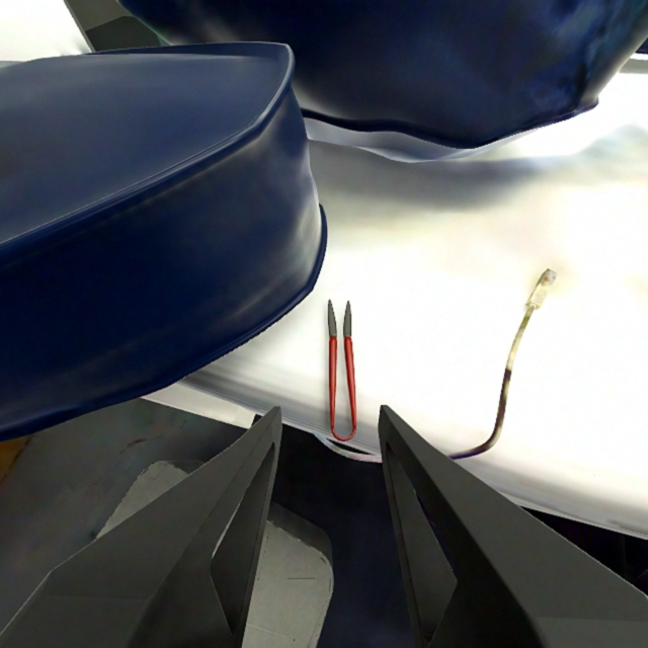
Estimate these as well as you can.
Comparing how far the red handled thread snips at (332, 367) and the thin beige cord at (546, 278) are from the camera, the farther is the thin beige cord.
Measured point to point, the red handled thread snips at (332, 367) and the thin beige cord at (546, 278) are 0.200 m apart.
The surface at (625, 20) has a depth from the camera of 0.152 m.
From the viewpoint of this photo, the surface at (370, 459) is 0.154 m away.
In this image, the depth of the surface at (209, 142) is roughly 0.086 m.
